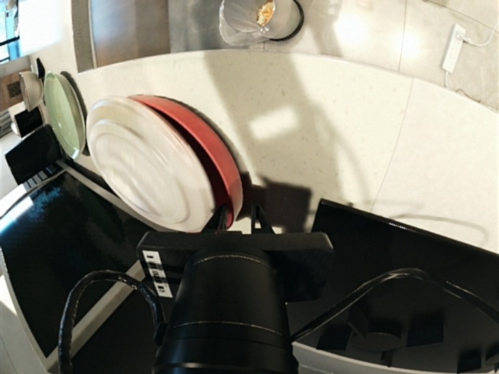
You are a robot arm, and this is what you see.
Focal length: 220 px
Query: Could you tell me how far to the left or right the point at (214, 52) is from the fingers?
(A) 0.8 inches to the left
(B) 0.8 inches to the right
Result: A
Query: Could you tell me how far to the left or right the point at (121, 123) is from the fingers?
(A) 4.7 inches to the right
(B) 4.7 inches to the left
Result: B
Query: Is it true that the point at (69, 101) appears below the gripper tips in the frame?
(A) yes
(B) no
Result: B
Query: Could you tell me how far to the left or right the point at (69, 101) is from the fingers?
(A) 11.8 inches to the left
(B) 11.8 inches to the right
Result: A
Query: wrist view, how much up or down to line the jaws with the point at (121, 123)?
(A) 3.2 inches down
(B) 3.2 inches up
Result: B
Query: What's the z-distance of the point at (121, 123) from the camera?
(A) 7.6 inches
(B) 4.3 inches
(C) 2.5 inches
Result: A
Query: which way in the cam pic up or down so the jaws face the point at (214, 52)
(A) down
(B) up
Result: B
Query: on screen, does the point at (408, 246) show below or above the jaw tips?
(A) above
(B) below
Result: B
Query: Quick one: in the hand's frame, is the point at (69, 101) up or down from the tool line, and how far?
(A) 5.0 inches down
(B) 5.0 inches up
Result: B
